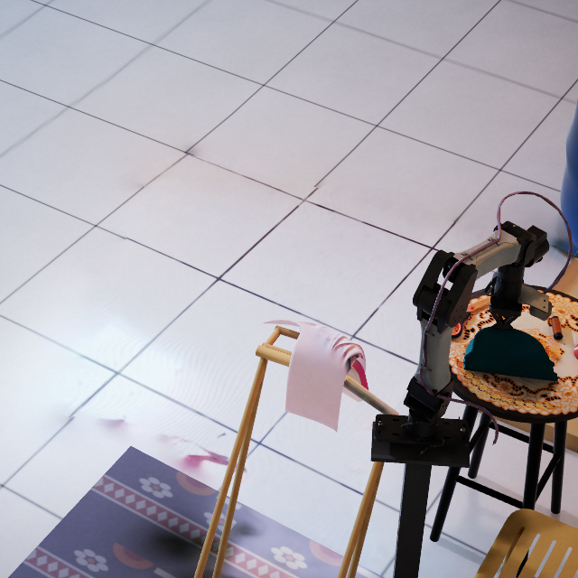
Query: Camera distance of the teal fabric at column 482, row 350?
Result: 3.26 m.
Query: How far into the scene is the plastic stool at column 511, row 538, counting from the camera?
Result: 3.29 m.
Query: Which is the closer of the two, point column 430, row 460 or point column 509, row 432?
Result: Point column 430, row 460.
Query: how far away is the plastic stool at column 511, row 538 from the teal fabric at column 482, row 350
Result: 0.43 m.
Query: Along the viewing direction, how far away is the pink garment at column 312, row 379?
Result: 3.34 m.
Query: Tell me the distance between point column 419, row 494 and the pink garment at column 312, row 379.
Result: 0.35 m.
